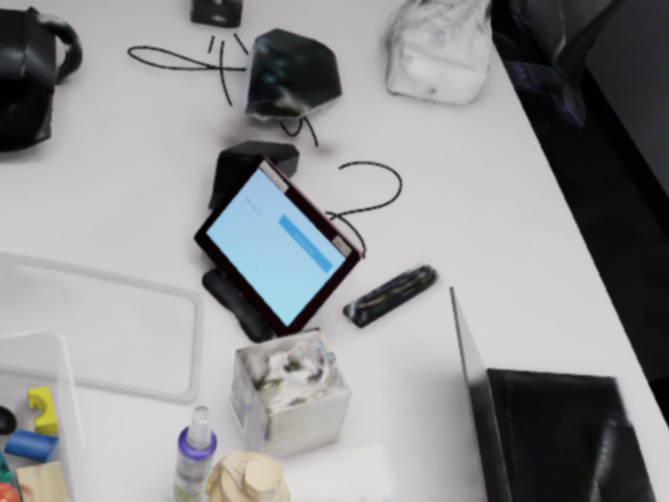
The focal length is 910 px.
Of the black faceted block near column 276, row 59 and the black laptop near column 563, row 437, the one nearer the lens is the black laptop.
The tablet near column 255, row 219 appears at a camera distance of 4.6 ft.
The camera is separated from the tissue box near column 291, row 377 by 3.9 ft.
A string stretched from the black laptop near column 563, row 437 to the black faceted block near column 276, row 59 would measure 2.9 ft.
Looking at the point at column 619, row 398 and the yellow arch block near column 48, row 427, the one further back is the point at column 619, row 398.
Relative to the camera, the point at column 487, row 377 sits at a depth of 4.7 ft.
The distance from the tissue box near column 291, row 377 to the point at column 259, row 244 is 0.9 ft.
